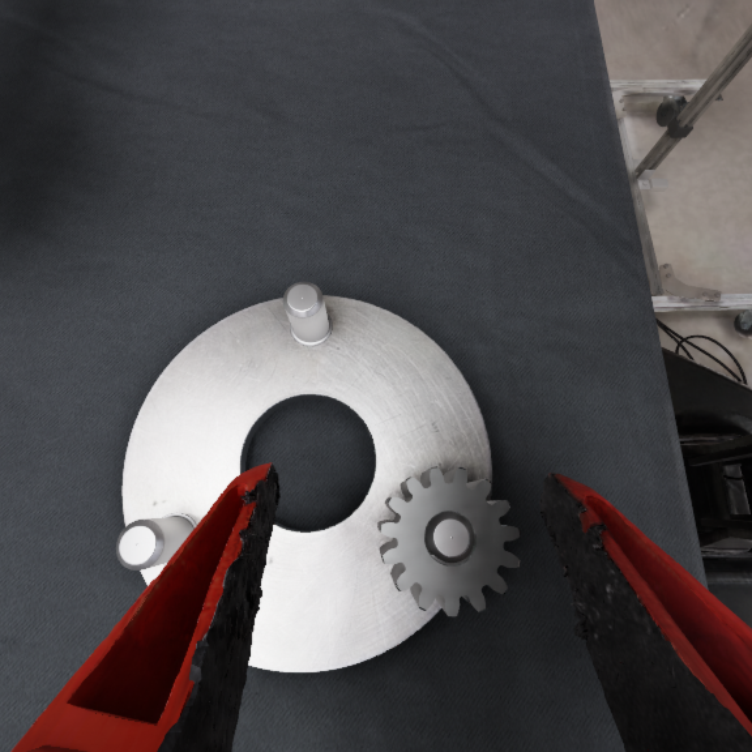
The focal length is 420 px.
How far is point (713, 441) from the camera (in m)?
0.673
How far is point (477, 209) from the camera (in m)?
0.201
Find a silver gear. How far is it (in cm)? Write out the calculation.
Pixel: (486, 526)
Opposite edges: (392, 563), (499, 523)
Span in the image = √((499 − 392)² + (563 − 523)²) = 114 px
True span ≈ 3.4 cm
Distance from the camera = focal length × true span ÷ span in the image = 420 × 3.4 ÷ 114 = 12.5 cm
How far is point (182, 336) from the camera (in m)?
0.182
